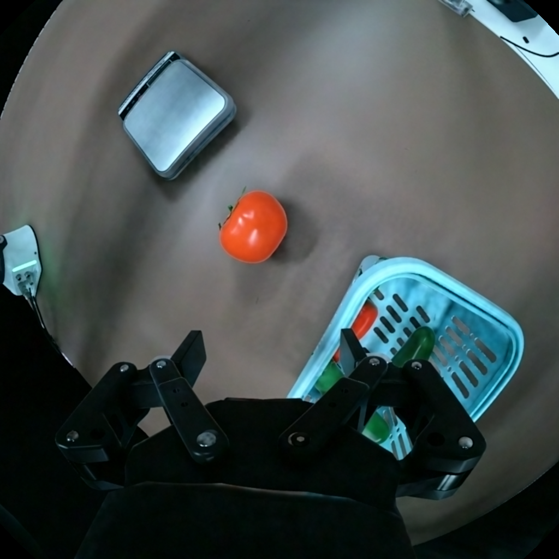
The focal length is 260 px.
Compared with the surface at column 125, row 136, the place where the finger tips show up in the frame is lower.
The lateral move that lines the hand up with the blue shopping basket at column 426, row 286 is 0.201 m right.
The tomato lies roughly 0.126 m from the fingertips.
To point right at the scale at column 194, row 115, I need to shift 0.109 m left and 0.219 m up.
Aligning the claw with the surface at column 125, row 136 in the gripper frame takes 0.268 m left and 0.237 m up.
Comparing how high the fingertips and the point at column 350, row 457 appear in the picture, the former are higher.
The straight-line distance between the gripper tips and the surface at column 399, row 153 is 0.278 m.
